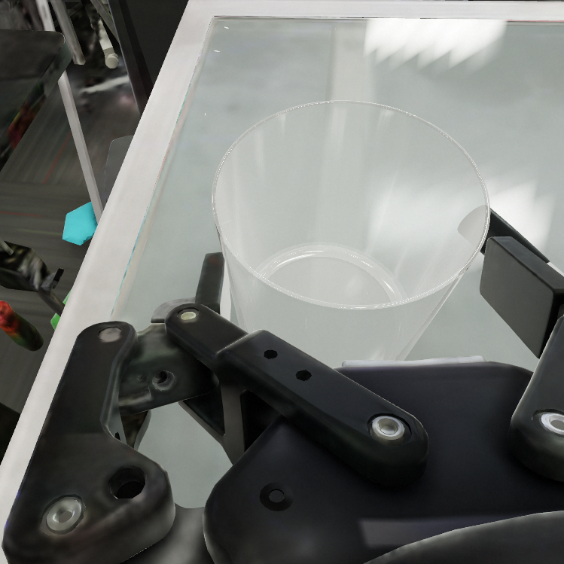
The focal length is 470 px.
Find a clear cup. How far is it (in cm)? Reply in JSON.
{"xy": [318, 207], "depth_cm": 20.6}
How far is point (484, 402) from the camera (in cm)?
8.5
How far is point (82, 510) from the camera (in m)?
0.07
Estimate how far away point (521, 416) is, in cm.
7.3
